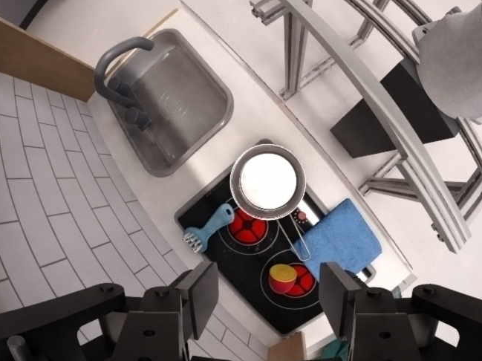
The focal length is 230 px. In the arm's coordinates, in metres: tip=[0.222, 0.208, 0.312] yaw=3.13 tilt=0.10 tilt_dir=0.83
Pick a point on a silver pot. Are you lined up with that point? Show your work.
Silver pot: at (266, 173)
Going straight down, the gripper lands at: (279, 209)
Error right in the image ~ -0.020 m
Error up in the image ~ 0.052 m
Image right, in the arm's axes = (cos(yaw), sin(yaw)) = (cos(3.13), sin(3.13)) = (-1.000, 0.012)
Image up, in the arm's axes = (-sin(yaw), cos(yaw)) = (-0.012, -1.000)
Move = error right * image right + error up * image up = -0.020 * (-1.000, 0.012) + 0.052 * (-0.012, -1.000) = (0.019, -0.052) m
Target = tip + move = (0.222, 0.208) + (0.019, -0.052) = (0.241, 0.156) m
Length of the move = sqrt(0.019**2 + (-0.052)**2) = 0.055 m
Lined up (within 0.02 m)? 0.055 >= 0.02, so no
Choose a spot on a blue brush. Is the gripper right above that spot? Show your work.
Blue brush: at (194, 239)
Going straight down, the gripper lands at: (279, 209)
Error right in the image ~ -0.124 m
Error up in the image ~ -0.046 m
Image right, in the arm's axes = (cos(yaw), sin(yaw)) = (cos(3.13), sin(3.13)) = (-1.000, 0.012)
Image up, in the arm's axes = (-sin(yaw), cos(yaw)) = (-0.012, -1.000)
Move = error right * image right + error up * image up = -0.124 * (-1.000, 0.012) + (-0.046) * (-0.012, -1.000) = (0.125, 0.045) m
Target = tip + move = (0.222, 0.208) + (0.125, 0.045) = (0.347, 0.253) m
Length of the move = sqrt(0.125**2 + 0.045**2) = 0.133 m
Lined up (within 0.02 m)? 0.133 >= 0.02, so no
